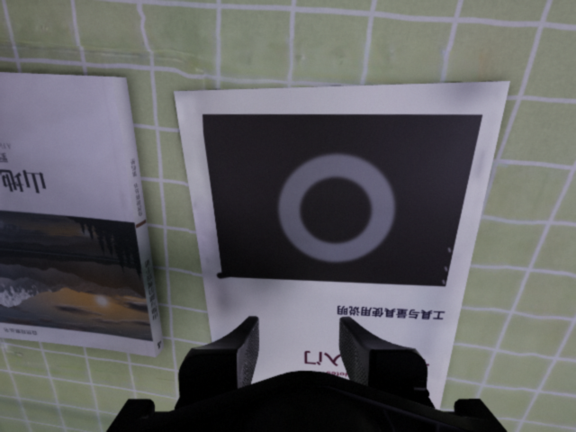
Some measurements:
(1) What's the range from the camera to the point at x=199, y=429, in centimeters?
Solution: I'd say 11.9 cm.
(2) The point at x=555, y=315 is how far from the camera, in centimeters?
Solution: Around 25.1 cm.
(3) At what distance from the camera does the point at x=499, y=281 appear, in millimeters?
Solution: About 244 mm.
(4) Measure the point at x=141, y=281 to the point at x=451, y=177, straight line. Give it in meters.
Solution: Close to 0.248 m.
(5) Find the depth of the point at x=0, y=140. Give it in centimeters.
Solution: Maybe 23.4 cm.
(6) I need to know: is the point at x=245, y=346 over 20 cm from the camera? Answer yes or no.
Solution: No
